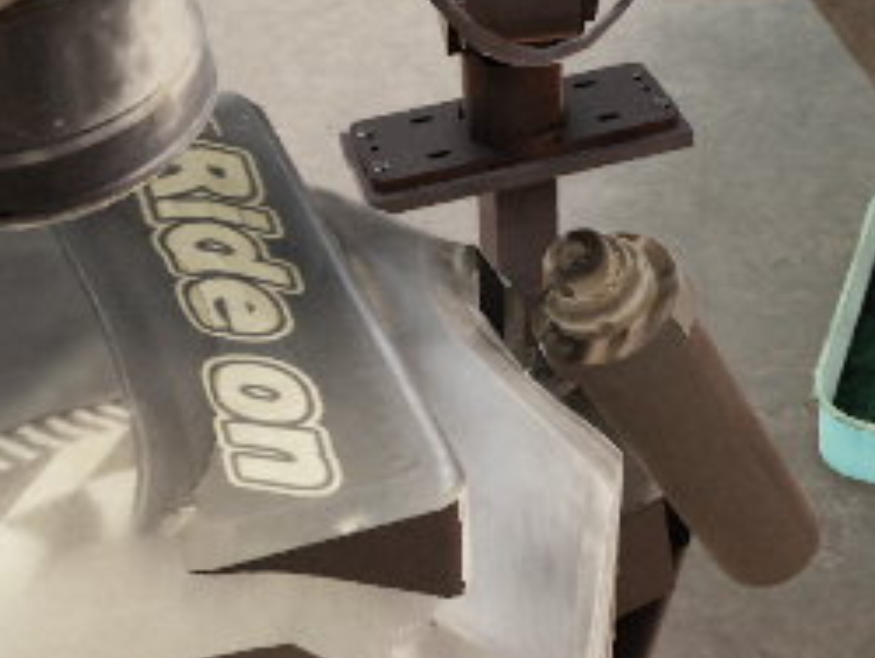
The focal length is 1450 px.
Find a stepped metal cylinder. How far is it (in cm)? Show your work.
Pixel: (575, 316)
Edge pixels: (553, 325), (643, 257)
Size in the image = sqrt((643 - 553)**2 + (325 - 257)**2) = 113 px
Actual size ~ 4.1 cm
Depth = focal length * actual size / size in the image = 1450 * 4.1 / 113 = 52.6 cm
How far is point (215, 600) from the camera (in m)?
0.379
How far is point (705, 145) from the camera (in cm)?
219.3
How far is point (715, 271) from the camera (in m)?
1.956
